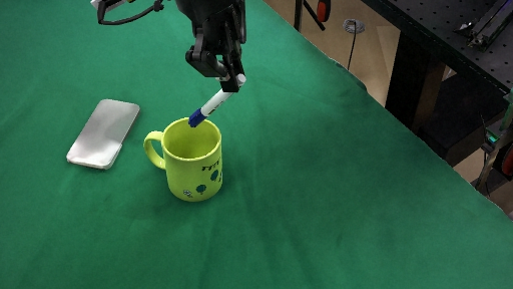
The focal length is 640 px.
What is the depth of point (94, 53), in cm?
119.0
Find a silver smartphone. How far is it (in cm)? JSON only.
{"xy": [112, 120], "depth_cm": 105.6}
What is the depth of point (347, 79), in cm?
113.4
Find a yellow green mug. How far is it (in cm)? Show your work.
Location: (189, 151)
Edge pixels: (174, 122), (207, 198)
Size in the image = √((207 − 174)² + (198 − 122)²) = 83 px
True size ≈ 12.3 cm
Distance from the camera = focal length × true size / size in the image = 640 × 12.3 / 83 = 94.8 cm
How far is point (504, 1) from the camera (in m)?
1.007
